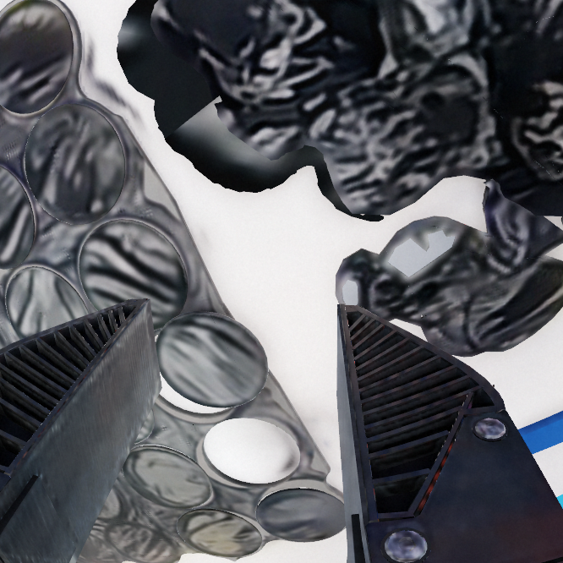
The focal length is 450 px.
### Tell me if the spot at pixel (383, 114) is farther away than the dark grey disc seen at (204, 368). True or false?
False

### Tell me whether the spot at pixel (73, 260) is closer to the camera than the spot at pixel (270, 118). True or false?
False

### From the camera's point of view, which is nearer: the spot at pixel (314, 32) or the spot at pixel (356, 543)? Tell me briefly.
Going with the spot at pixel (356, 543).

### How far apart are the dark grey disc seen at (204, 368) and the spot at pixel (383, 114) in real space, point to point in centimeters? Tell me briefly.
Around 10.0 centimetres.

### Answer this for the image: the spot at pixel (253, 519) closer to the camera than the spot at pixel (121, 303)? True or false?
False

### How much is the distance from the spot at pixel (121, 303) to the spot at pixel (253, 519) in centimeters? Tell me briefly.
About 13.1 centimetres apart.

